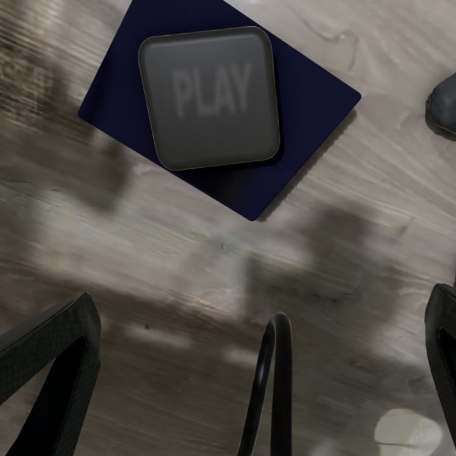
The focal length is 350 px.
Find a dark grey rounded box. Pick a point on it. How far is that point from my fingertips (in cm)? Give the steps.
Where the fingertips would meet: pixel (259, 307), depth ≈ 10.0 cm
Dark grey rounded box: pixel (183, 92), depth ≈ 22.6 cm
Forward = object depth - fingertip depth = 22.6 - 10.0 = 12.6 cm
Right of the fingertips ≈ -5.1 cm
Down from the fingertips ≈ -11.7 cm
Total distance = √(forward² + right² + down²) = √(12.6² + (-5.1)² + (-11.7)²) = 17.9 cm
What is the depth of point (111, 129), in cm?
26.2
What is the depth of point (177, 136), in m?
0.24
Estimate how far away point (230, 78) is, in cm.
22.3
